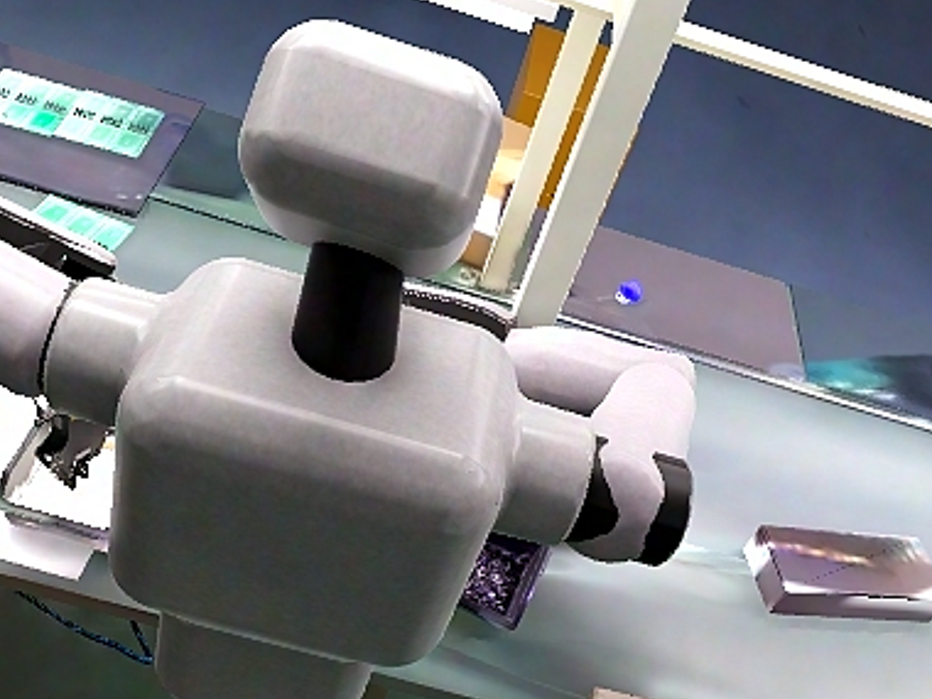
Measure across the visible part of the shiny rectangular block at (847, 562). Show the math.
Physical span ~ 12.0 cm
Opposite edges: (844, 618), (849, 532)
Span in pixels = sqrt((849 - 844)**2 + (618 - 532)**2) = 86 px
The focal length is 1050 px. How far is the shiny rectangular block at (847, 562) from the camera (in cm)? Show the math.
Distance = focal length * physical span / span in pixels = 1050 * 12.0 / 86 = 146.5 cm
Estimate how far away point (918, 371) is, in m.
1.890
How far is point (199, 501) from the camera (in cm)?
67.1
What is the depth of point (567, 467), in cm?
72.9
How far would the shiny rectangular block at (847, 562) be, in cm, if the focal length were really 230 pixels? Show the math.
Distance = focal length * physical span / span in pixels = 230 * 12.0 / 86 = 32.1 cm
